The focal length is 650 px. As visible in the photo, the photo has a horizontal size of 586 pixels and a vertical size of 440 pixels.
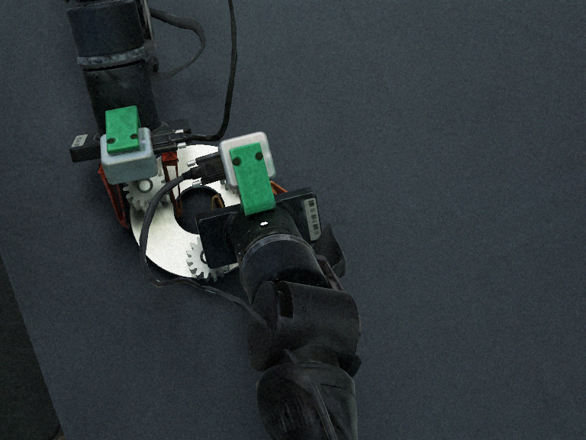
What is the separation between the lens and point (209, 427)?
2.023 feet

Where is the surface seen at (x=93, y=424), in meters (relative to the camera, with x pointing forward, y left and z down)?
(0.610, 0.188, 0.192)

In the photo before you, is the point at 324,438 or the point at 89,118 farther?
the point at 89,118

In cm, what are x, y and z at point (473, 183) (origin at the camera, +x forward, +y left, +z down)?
(69.5, -19.4, -3.9)

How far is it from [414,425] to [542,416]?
12.9cm

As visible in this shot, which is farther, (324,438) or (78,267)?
(78,267)

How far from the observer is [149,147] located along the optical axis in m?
0.533

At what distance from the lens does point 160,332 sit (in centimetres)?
63.5

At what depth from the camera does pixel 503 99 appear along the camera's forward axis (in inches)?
28.44

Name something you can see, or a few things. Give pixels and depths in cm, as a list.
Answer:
- silver gear [194,264]: 60.7 cm

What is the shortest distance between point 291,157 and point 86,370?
0.295 metres

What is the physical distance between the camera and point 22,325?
1.188 metres

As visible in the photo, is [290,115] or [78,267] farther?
[290,115]

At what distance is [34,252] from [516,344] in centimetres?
49.3

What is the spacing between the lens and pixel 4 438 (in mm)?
1138

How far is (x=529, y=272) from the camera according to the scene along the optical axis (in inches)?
26.59

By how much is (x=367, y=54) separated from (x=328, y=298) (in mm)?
378

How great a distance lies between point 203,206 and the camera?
669 mm
